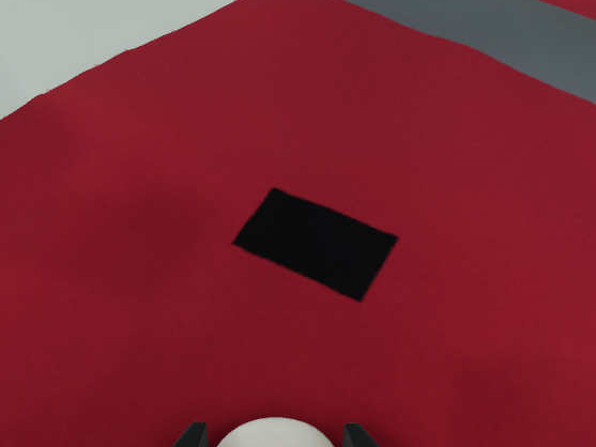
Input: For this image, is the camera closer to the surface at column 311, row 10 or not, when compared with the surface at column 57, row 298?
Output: No
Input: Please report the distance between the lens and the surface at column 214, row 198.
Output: 154 mm or so.
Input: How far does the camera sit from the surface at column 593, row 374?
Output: Roughly 124 mm from the viewpoint.
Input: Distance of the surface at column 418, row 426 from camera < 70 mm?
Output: No
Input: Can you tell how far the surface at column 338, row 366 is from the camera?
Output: Around 122 mm.
